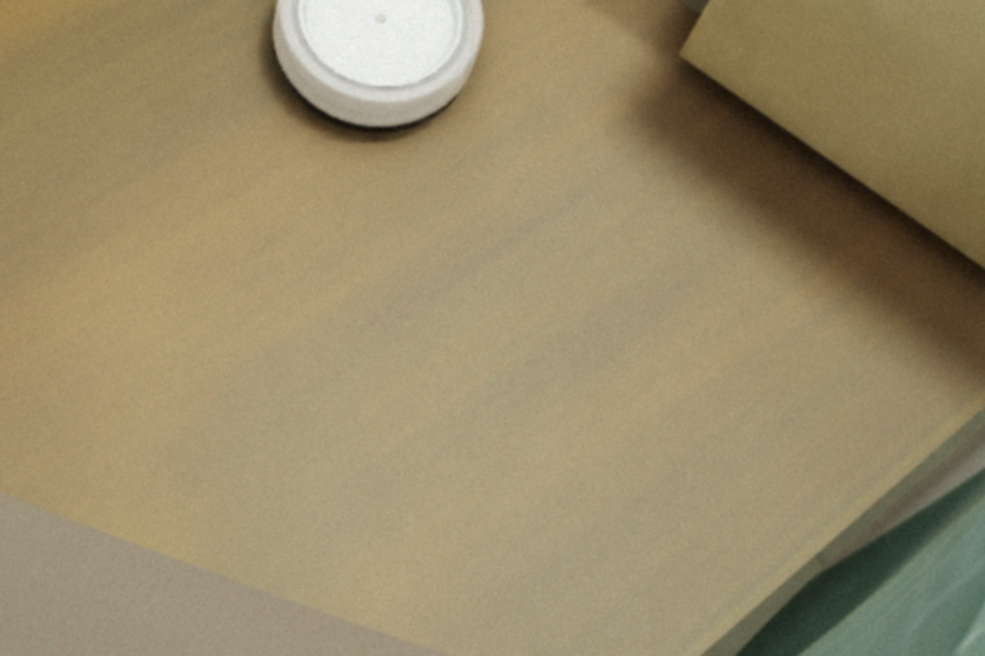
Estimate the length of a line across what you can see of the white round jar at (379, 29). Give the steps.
True size ≈ 7.0 cm
Edge pixels: (275, 12), (479, 46)
Size in the image = √((479 - 275)² + (46 - 12)²) = 207 px
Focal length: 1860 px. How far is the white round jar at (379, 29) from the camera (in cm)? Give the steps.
Depth = focal length · true size / size in the image = 1860 · 7.0 / 207 = 62.9 cm
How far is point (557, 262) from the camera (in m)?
0.66
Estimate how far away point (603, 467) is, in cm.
62.7
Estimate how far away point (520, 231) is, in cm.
65.6
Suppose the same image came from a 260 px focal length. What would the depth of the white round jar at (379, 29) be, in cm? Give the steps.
Depth = focal length · true size / size in the image = 260 · 7.0 / 207 = 8.8 cm
